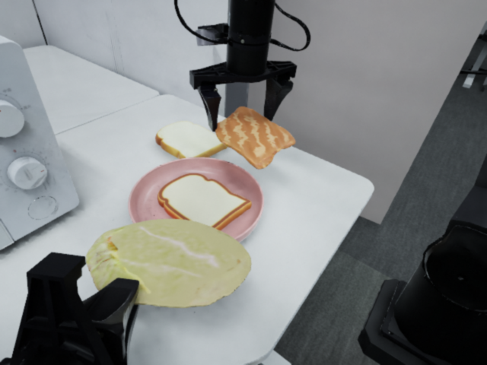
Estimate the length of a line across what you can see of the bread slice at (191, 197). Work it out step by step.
True size ≈ 14.6 cm
Endpoints: (160, 189), (245, 211)
Apparent size = √((245 - 160)² + (211 - 189)²) = 88 px
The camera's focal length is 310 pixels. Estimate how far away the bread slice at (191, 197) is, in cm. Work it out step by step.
Depth = focal length · true size / apparent size = 310 · 14.6 / 88 = 51.4 cm
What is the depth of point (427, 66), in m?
1.100
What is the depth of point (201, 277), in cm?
28.7
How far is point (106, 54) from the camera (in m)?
0.927
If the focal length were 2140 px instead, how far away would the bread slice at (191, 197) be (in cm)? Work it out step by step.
Depth = focal length · true size / apparent size = 2140 · 14.6 / 88 = 355.0 cm
